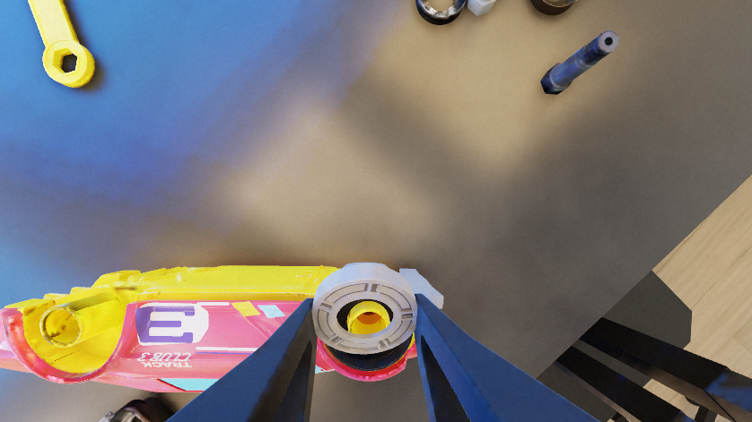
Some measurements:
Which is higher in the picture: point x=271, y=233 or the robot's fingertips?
point x=271, y=233
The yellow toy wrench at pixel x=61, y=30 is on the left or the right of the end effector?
left
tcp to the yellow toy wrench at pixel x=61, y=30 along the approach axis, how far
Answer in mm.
about 202 millimetres
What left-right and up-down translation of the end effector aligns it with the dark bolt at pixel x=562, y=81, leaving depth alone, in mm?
right by 155 millimetres, up by 72 millimetres
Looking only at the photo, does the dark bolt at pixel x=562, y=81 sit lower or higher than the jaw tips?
higher
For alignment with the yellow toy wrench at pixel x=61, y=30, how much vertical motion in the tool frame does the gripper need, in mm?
up by 105 millimetres
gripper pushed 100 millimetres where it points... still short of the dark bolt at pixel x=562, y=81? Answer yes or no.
yes
